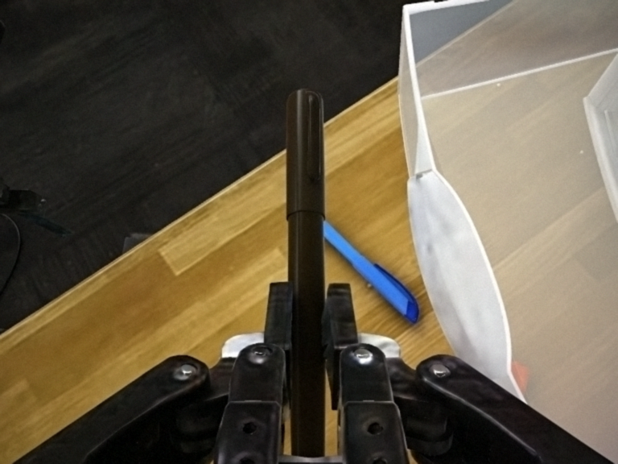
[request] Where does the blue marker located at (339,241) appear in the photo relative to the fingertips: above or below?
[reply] above
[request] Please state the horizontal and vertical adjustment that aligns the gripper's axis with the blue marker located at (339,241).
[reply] right by 2.4 centimeters / down by 8.1 centimeters
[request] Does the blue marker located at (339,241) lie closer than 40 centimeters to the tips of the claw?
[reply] yep
